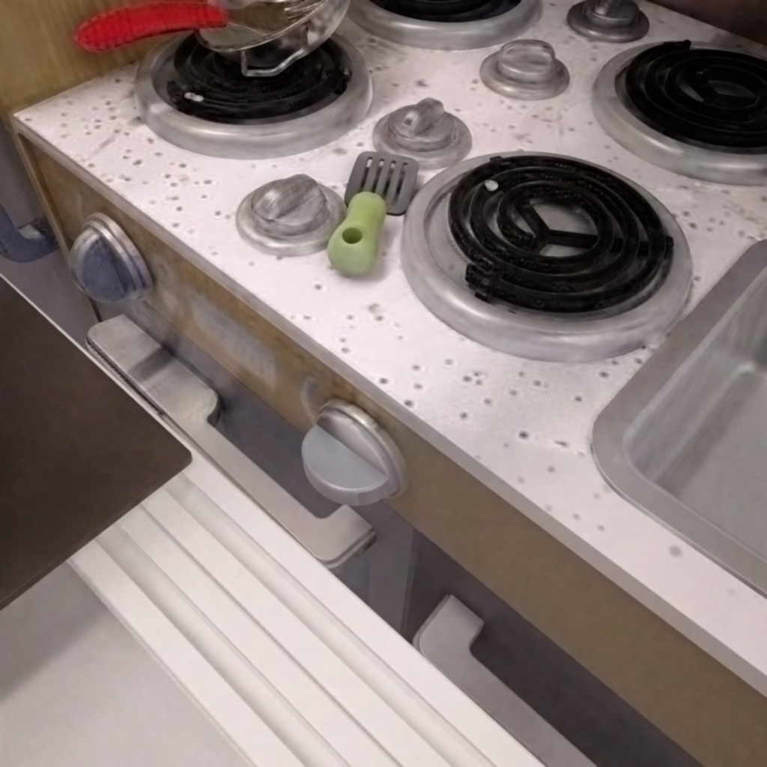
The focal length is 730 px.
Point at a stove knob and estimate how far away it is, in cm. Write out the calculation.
Location: (434, 131)
Endpoints: (390, 139), (451, 116)
Size in the image = sqrt((451 - 390)^2 + (139 - 116)^2) = 65 px
Actual size ≈ 3.6 cm
Distance from the camera = focal length * actual size / size in the image = 730 * 3.6 / 65 = 40.4 cm
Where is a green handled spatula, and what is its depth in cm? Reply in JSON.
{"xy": [365, 221], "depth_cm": 32.6}
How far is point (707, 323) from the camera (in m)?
0.317
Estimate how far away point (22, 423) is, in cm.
18.6
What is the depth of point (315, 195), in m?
0.350
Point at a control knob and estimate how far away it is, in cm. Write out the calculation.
Location: (360, 469)
Endpoints: (310, 429), (380, 499)
Size in the image = sqrt((380 - 310)^2 + (499 - 429)^2) = 99 px
Actual size ≈ 4.8 cm
Distance from the camera = focal length * actual size / size in the image = 730 * 4.8 / 99 = 35.4 cm
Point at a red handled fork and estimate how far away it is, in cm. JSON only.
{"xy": [105, 33], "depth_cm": 38.2}
